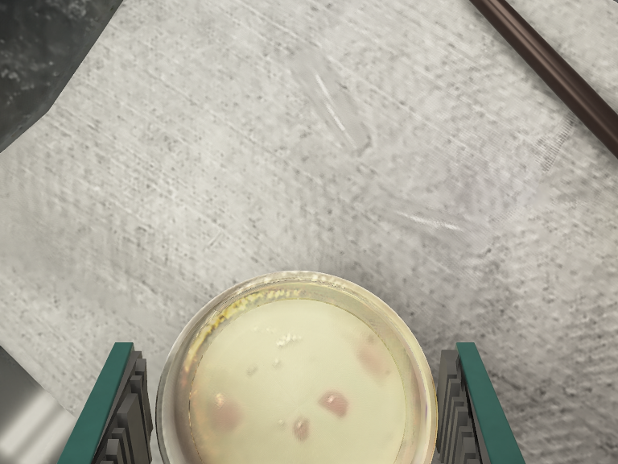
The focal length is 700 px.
Prompt: Where does the brown handled brush lie vertically with respect to the gripper's line of approach, according to the wrist camera?
Response: Up 0.047 m

Prompt: Would you need to slide right to line up with the brown handled brush? Return a boolean.
Response: True

Prompt: Would the hand remain short of the brown handled brush following a 0.2 m forward move along its axis? Return a boolean.
Response: False

